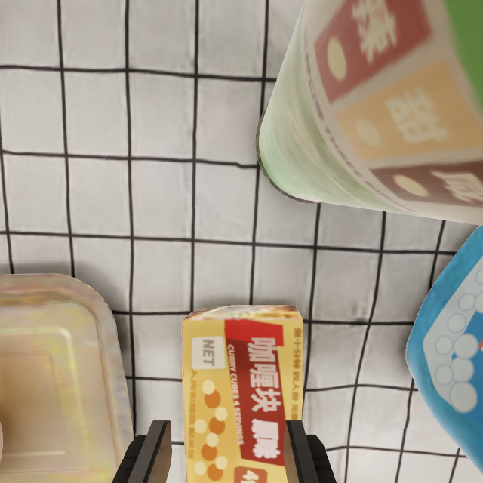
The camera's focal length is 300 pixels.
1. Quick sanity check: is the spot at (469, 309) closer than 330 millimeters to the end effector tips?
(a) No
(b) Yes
(b) Yes
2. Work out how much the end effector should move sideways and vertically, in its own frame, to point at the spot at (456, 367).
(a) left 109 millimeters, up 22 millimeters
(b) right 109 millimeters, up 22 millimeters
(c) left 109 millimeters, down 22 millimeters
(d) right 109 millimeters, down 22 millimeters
(b) right 109 millimeters, up 22 millimeters
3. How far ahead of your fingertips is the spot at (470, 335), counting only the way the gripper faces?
25 millimeters
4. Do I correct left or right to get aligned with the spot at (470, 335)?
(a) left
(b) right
(b) right
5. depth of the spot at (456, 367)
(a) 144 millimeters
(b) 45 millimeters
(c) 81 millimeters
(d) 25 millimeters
(a) 144 millimeters
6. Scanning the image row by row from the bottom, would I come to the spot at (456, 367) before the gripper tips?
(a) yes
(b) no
(b) no
